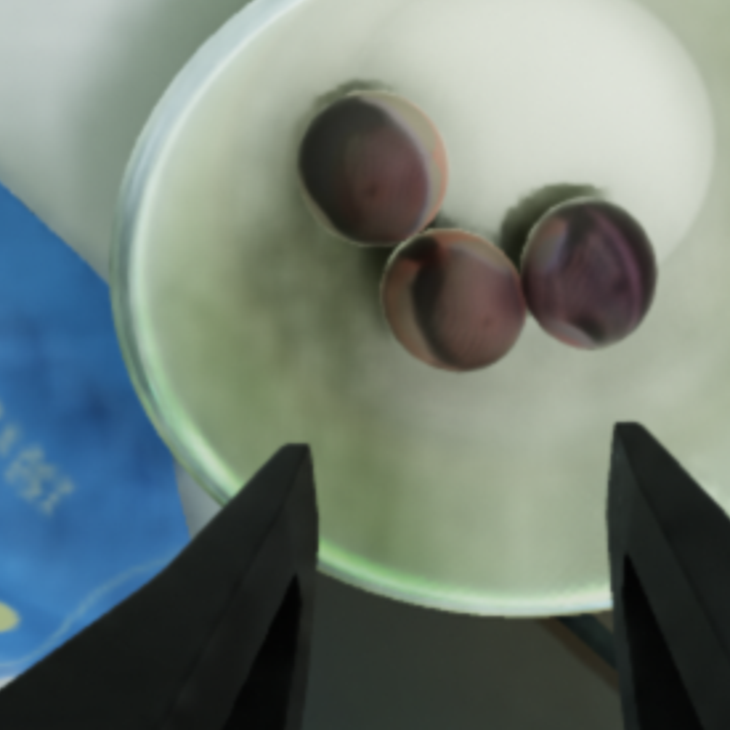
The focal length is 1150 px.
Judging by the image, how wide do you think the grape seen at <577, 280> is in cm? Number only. 2.4
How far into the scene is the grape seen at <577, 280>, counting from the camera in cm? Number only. 19.5
